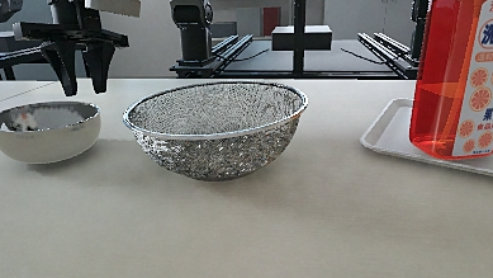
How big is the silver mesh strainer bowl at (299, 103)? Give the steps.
True span ≈ 17.2 cm
Edge pixels: (132, 130), (296, 130)
Span in pixels = 296 − 132 = 164 px
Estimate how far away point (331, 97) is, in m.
0.689
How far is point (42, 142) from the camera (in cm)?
39.6
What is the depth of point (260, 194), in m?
0.351
